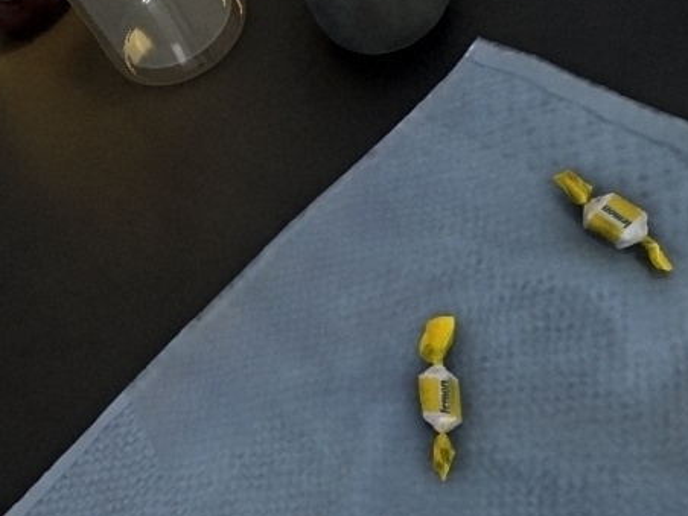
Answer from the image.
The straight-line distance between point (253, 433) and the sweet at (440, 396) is 8.0 cm.
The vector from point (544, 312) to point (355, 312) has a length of 7.5 cm.
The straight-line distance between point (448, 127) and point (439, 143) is 1.0 cm.
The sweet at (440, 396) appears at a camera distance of 22.4 cm.
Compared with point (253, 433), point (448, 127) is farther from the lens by 4.5 cm.
